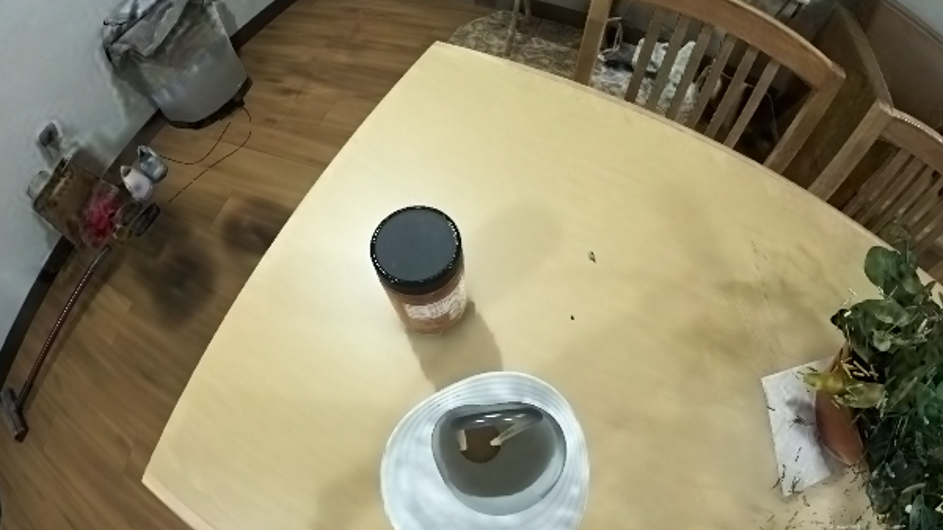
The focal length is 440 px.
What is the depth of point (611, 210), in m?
0.504
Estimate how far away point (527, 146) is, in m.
0.541
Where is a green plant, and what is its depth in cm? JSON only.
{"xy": [910, 369], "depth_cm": 26.5}
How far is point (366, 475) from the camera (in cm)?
39.4
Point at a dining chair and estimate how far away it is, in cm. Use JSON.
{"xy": [830, 82], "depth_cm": 52.1}
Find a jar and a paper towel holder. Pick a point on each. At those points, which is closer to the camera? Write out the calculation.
Jar: pixel (433, 309), depth: about 38.0 cm
Paper towel holder: pixel (526, 416), depth: about 14.4 cm
Comparison: 14.4 < 38.0
Closer to the camera: paper towel holder
